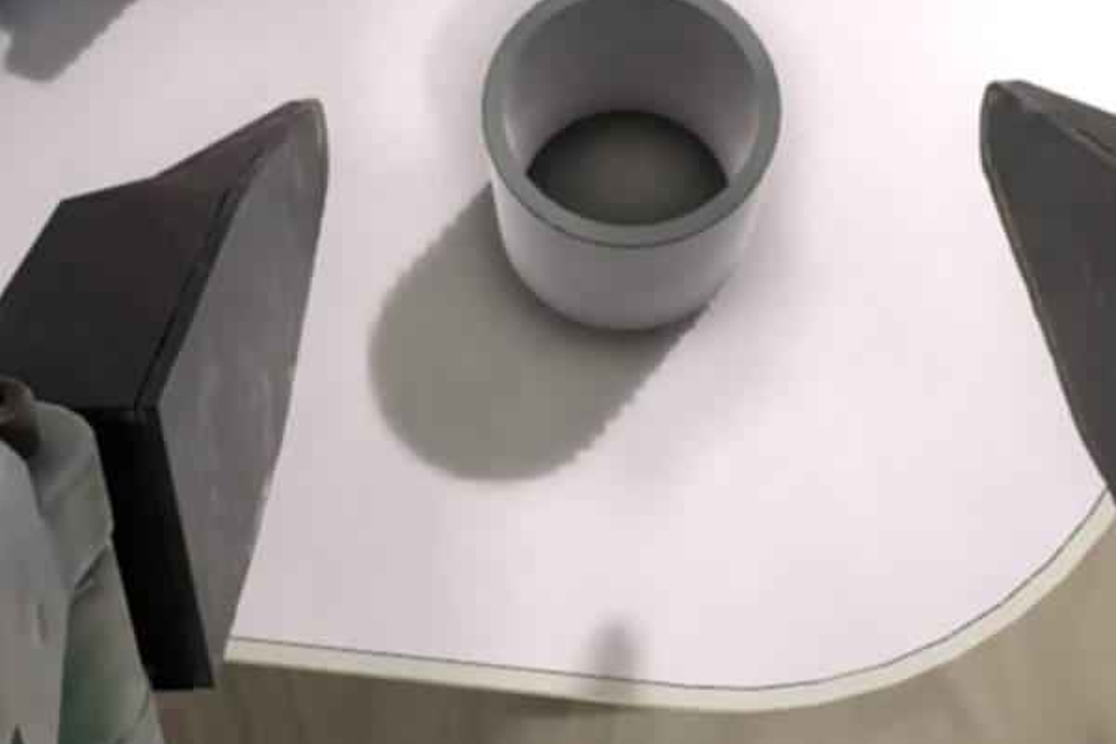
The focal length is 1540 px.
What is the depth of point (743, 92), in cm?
17.7
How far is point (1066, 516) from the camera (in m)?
0.188
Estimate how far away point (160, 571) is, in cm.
8.7
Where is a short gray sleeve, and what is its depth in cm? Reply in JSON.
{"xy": [564, 36], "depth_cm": 17.9}
